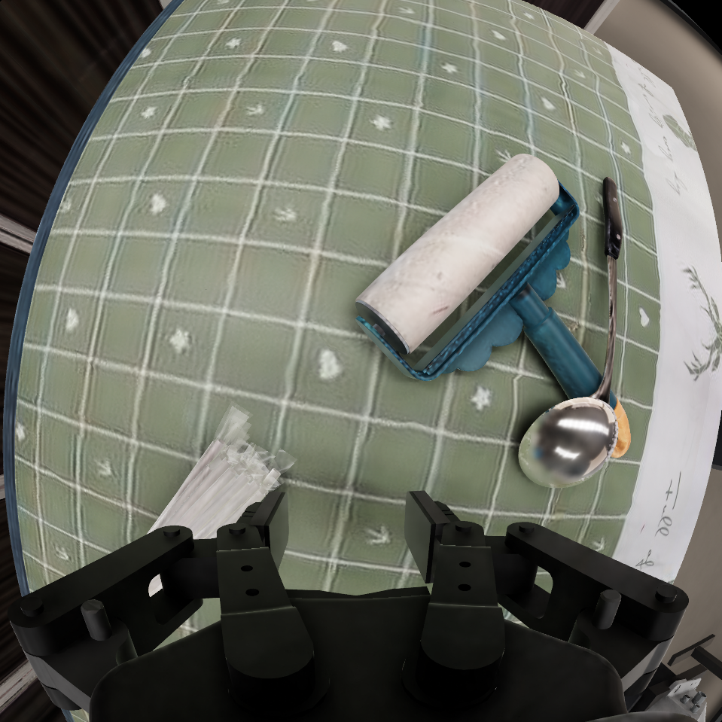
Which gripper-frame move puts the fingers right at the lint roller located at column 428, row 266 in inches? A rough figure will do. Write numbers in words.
right two inches, up four inches and forward two inches
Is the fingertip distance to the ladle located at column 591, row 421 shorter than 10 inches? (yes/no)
yes
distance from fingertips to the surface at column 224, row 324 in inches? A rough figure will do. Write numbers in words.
six inches
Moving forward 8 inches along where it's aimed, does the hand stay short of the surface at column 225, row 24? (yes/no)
no
